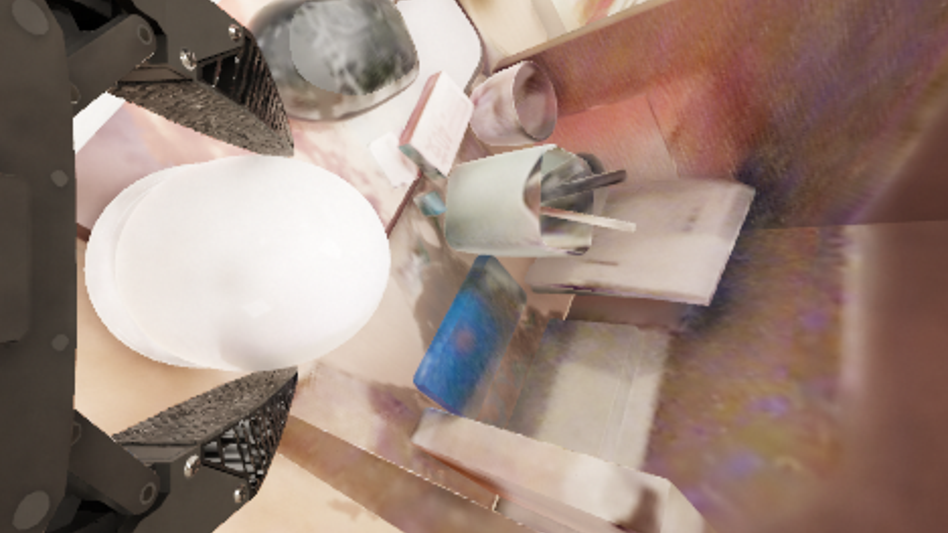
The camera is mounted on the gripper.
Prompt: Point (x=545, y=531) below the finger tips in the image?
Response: Yes.

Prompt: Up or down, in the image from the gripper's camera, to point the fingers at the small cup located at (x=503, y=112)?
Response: Up.

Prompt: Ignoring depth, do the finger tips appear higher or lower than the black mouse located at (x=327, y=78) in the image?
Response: Lower.

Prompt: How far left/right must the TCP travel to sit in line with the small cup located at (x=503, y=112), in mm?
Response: 84 mm right.

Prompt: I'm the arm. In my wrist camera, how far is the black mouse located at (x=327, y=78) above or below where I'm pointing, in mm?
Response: 99 mm up.

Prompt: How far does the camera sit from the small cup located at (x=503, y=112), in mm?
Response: 345 mm.

